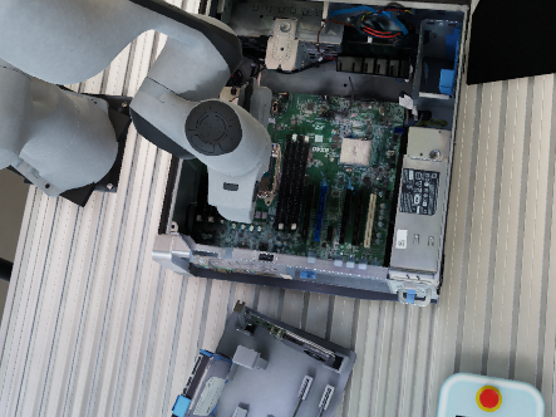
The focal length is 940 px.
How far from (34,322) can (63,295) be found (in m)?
0.064

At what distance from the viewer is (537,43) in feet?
4.977

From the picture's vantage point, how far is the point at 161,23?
1107mm

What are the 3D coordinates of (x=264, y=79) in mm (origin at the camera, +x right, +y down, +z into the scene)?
(-23, -217, 1572)

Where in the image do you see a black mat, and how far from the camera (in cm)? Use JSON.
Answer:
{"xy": [522, 6], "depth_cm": 153.5}

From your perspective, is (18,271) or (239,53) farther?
(18,271)

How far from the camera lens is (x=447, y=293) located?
1.454 meters

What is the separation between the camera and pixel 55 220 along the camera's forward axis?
159.4 centimetres

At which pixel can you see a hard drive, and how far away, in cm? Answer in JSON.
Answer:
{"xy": [212, 381], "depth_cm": 137.9}

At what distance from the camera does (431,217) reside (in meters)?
1.316

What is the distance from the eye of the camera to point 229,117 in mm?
1147

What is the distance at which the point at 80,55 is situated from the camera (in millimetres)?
1003

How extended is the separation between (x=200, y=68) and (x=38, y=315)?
0.591m

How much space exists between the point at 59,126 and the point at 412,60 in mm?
566

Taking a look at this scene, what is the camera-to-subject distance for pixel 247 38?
4.924 feet

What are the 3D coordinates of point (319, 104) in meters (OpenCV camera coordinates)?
(0.068, -0.171, 1.535)

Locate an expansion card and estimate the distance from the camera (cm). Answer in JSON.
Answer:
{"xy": [296, 346], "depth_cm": 140.9}

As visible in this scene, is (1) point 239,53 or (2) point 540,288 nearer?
(1) point 239,53

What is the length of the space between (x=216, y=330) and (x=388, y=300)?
277 millimetres

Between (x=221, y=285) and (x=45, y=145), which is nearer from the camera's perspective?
(x=45, y=145)
